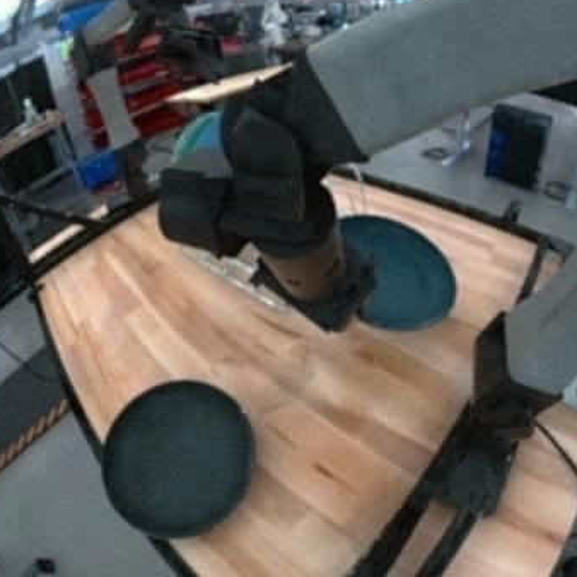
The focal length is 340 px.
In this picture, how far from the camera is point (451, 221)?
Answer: Maybe 61.0cm.
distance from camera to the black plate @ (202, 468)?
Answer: 34.3cm from the camera.
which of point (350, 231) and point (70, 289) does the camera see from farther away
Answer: Looks like point (70, 289).
